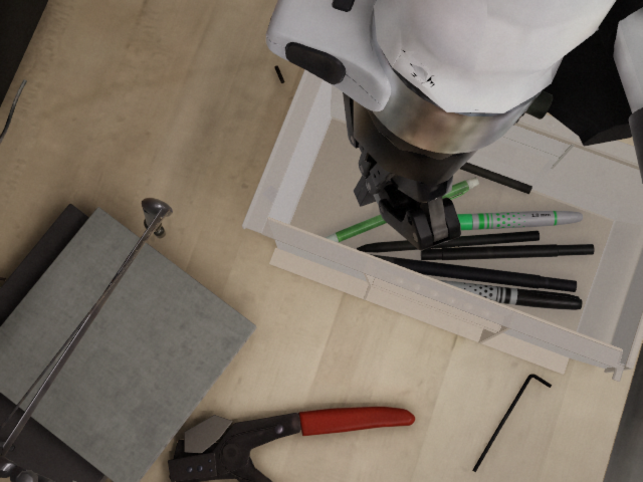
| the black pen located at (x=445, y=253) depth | 760 millimeters |
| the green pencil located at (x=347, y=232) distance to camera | 763 millimeters |
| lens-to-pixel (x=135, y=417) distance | 709 millimeters |
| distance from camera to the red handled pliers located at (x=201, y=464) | 728 millimeters |
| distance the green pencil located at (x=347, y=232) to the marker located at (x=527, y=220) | 139 millimeters |
